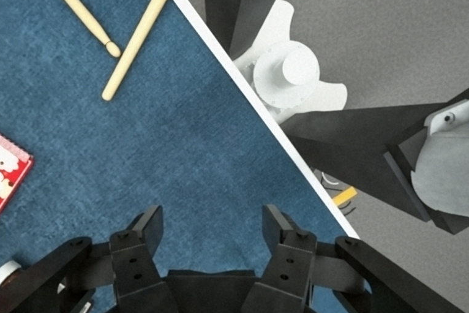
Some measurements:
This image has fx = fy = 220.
Please give the horizontal and the vertical move that line up the jaws with the wooden stick near 130,54.
A) 4.7 in to the left, 6.4 in down
B) 4.7 in to the left, 6.4 in up
C) 4.7 in to the right, 6.4 in down
D) 4.7 in to the right, 6.4 in up
=> B)
How far laterally do the gripper fingers have to travel to be aligned with point 178,62?
A) 2.1 in to the left
B) 2.1 in to the right
=> A)
Where do I need to move, side to side and up and down, to be pointing at point 157,46?
A) 3.3 in to the right, 7.0 in down
B) 3.3 in to the left, 7.0 in up
C) 3.3 in to the left, 7.0 in down
D) 3.3 in to the right, 7.0 in up
=> B)
If I want the fingers aimed exactly at point 266,258, how do I shift them without going forward?
A) 3.6 in to the right, 6.6 in up
B) 3.6 in to the right, 6.6 in down
C) 3.6 in to the left, 6.6 in up
D) 3.6 in to the left, 6.6 in down
=> B)
